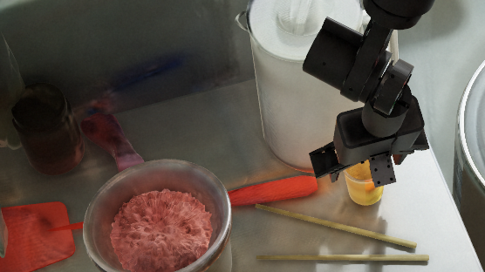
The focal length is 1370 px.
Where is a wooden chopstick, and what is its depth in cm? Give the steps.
Location: (369, 257)
Edge pixels: (256, 257), (428, 257)
Apparent size = 428 - 256 = 172 px
True size ≈ 22.3 cm
Depth = focal length · true size / apparent size = 1370 · 22.3 / 172 = 177.6 cm
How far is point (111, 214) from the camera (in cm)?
172.5
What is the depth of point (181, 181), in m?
1.74
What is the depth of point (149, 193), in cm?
172.1
